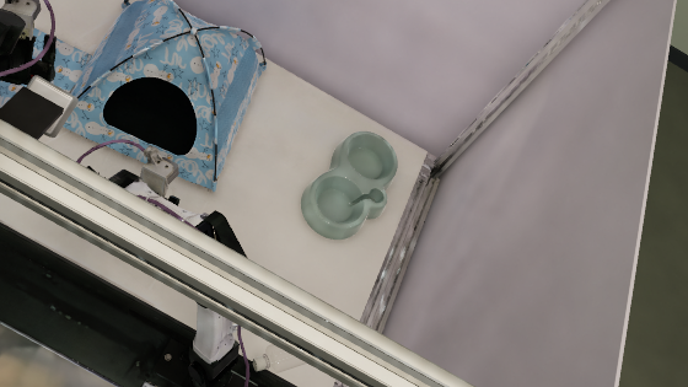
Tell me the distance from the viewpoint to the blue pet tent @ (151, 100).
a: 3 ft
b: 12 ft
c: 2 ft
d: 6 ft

d

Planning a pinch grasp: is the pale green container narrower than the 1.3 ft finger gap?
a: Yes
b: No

a

